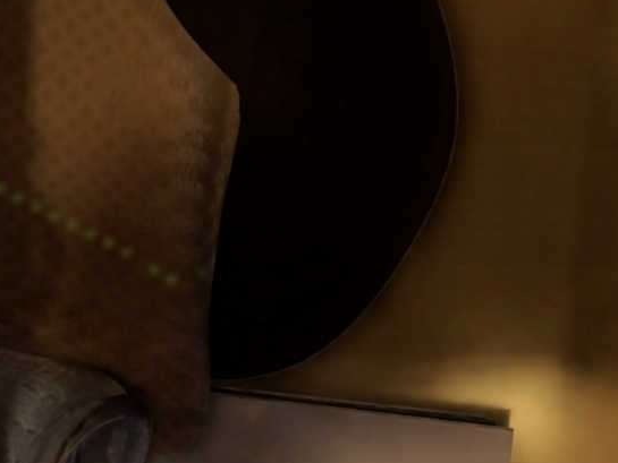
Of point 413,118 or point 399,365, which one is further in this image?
point 399,365

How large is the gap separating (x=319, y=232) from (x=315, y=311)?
32 millimetres

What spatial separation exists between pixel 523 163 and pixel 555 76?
38mm

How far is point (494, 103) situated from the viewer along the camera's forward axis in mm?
327

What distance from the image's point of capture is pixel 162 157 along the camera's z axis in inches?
12.94

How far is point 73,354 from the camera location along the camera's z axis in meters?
0.340

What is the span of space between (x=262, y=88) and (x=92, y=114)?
6.6cm

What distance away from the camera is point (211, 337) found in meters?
0.337

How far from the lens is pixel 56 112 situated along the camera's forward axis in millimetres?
334

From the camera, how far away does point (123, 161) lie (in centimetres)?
33.1

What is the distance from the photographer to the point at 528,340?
32.9 centimetres

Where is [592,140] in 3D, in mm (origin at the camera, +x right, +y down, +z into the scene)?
(117, -38, 319)

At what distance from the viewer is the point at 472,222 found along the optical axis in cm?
33.1

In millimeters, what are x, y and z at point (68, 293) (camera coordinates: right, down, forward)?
(-93, 26, 338)

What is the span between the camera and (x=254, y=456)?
0.341 m

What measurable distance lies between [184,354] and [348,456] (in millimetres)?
79

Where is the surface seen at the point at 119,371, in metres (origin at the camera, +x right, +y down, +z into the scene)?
(-0.075, 0.057, 0.338)

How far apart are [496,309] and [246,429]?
0.383 feet

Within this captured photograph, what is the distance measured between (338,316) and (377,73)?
9.8 centimetres
